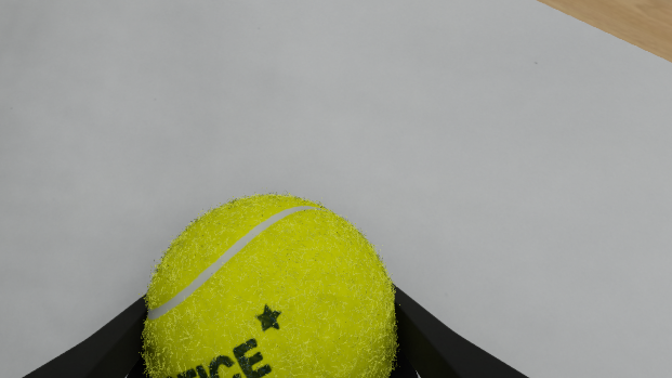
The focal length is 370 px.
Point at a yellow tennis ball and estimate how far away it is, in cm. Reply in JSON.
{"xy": [318, 348], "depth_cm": 7.2}
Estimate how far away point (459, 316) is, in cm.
14.5
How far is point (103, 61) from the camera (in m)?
0.197
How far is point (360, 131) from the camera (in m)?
0.181
